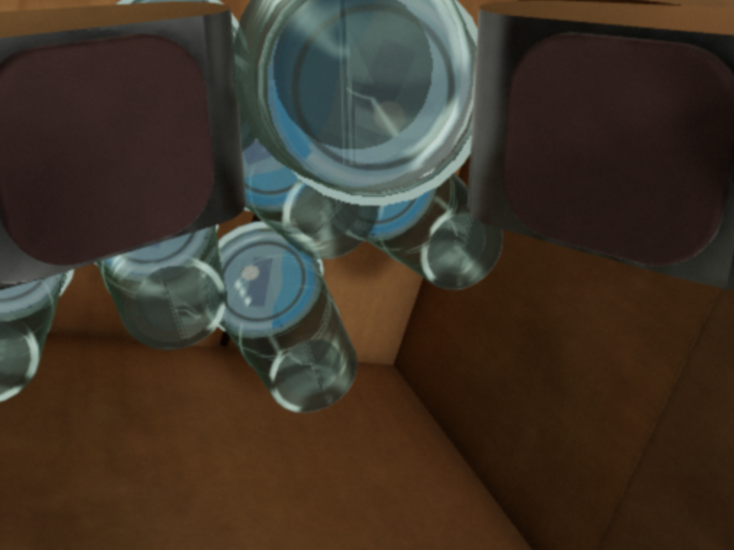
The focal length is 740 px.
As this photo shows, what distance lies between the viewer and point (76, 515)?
9.47 inches

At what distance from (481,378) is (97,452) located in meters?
0.17

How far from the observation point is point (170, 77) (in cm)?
10.3

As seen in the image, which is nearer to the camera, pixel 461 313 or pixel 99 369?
pixel 99 369

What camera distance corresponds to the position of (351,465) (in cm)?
31.3

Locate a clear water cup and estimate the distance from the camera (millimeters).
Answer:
(365,129), 114 millimeters

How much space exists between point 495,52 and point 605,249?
0.03m

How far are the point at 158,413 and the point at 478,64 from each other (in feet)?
0.78

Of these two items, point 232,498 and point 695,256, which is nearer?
point 695,256

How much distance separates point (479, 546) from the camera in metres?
0.29

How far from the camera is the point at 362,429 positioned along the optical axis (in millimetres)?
343

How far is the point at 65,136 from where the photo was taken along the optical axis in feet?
0.32

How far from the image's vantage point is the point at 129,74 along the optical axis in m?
0.10

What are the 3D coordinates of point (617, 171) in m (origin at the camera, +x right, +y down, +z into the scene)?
(0.034, -0.014, 0.100)

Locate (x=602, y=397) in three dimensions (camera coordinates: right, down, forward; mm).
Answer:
(86, 45, 273)

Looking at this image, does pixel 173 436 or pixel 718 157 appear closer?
pixel 718 157

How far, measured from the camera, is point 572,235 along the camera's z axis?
0.354 feet
